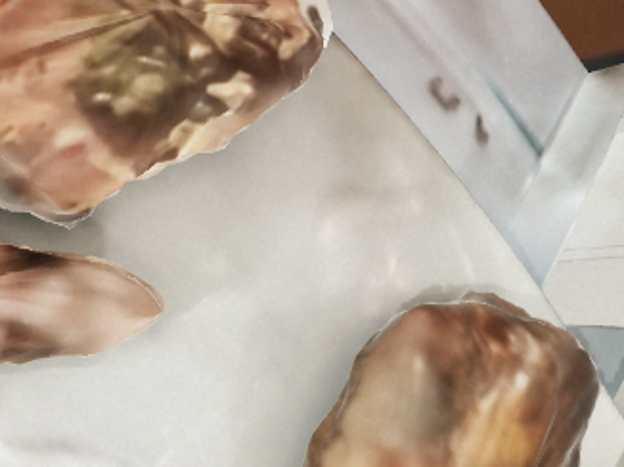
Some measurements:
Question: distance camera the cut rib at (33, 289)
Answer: 178 millimetres.

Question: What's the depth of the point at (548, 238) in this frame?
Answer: 445 millimetres.

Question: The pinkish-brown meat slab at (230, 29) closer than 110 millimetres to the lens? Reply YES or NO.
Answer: NO.

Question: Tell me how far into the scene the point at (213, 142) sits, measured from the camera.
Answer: 233 millimetres.

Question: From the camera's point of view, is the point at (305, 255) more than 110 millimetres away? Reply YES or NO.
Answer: YES.

